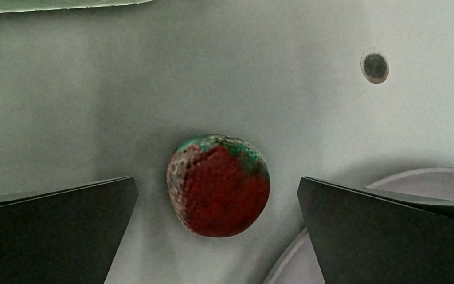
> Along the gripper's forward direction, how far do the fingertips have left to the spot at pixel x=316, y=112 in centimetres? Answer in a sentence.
Ignoring sideways offset, the spot at pixel x=316, y=112 is ahead of the fingertips along the gripper's axis by 5.4 centimetres.
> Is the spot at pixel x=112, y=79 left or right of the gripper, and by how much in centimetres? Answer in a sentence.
The lateral offset of the spot at pixel x=112, y=79 from the gripper fingertips is 5.4 centimetres left.
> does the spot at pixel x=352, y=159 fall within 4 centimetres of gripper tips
no
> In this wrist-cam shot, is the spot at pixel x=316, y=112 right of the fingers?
yes
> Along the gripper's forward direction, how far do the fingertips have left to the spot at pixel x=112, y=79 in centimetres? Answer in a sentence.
The along-axis distance from the fingertips to the spot at pixel x=112, y=79 works out to 4.3 centimetres.
